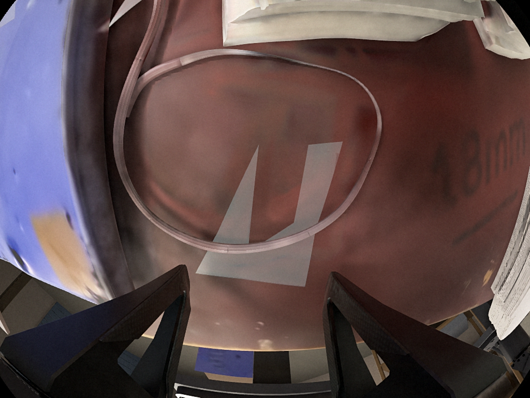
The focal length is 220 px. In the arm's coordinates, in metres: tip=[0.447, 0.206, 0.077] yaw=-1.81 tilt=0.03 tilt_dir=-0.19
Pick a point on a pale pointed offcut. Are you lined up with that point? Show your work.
Pale pointed offcut: at (129, 4)
Where the gripper would land: (256, 266)
Gap right in the picture ~ -0.065 m
Gap up in the picture ~ 0.126 m
Picture right, in the arm's axes = (cos(yaw), sin(yaw)) = (cos(-1.81), sin(-1.81)) = (-0.237, -0.972)
Picture up, in the arm's axes = (-sin(yaw), cos(yaw)) = (0.972, -0.237)
Move = gap right * picture right + gap up * picture up = -0.065 * (-0.237, -0.972) + 0.126 * (0.972, -0.237) = (0.138, 0.033) m
Target = tip + move = (0.447, 0.206) + (0.138, 0.033) = (0.585, 0.239) m
Distance to move = sqrt(0.138**2 + 0.033**2) = 0.142 m
Lined up (within 0.02 m)? 0.142 >= 0.02, so no
